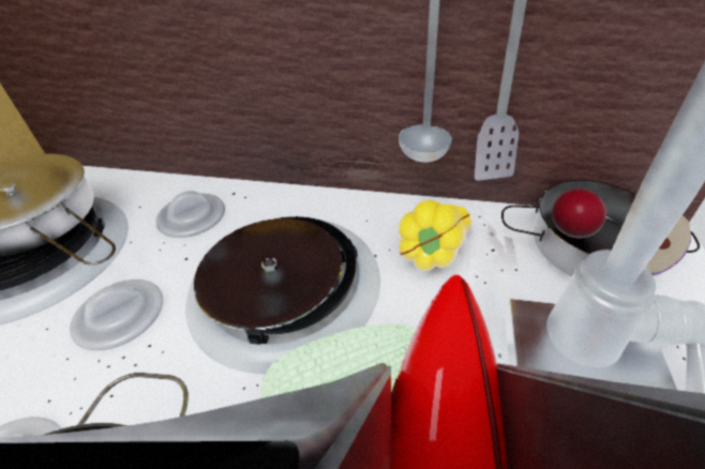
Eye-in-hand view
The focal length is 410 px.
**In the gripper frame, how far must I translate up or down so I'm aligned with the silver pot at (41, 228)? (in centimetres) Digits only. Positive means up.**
-5.9

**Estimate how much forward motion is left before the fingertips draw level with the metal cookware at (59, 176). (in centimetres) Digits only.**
22.5

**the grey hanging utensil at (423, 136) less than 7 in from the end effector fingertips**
nope

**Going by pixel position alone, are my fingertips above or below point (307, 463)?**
above

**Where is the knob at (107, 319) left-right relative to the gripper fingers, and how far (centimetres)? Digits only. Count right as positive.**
-18.4

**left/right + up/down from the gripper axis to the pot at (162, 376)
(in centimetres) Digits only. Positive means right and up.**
-9.5, -5.5

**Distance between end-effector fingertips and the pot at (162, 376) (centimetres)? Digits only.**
12.2

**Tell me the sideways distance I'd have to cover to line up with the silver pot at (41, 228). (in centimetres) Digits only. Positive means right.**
-24.3

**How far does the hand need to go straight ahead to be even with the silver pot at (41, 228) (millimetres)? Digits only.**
182

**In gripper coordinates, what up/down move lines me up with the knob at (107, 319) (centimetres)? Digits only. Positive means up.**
-10.1

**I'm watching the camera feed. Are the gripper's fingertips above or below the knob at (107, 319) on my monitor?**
below

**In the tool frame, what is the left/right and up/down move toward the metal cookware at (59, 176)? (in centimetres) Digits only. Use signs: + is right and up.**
-25.5, -3.8

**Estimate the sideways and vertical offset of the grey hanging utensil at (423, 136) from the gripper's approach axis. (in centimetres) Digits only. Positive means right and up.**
1.6, -1.5

